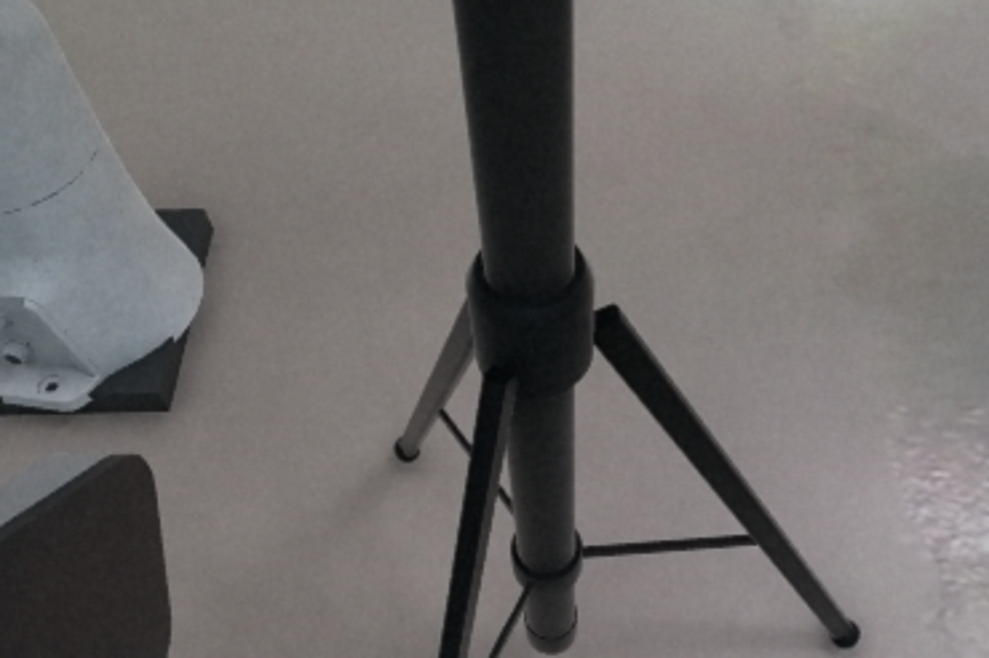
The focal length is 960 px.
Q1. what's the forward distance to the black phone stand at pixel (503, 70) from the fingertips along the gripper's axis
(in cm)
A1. 13 cm

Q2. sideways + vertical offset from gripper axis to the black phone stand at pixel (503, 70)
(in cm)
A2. left 2 cm, up 5 cm

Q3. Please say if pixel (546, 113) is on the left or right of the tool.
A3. left

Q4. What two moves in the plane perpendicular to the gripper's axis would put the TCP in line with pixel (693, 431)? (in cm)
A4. right 4 cm, down 7 cm

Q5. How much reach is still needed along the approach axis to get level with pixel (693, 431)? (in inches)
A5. 10 in

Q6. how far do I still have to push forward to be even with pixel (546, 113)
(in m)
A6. 0.14 m

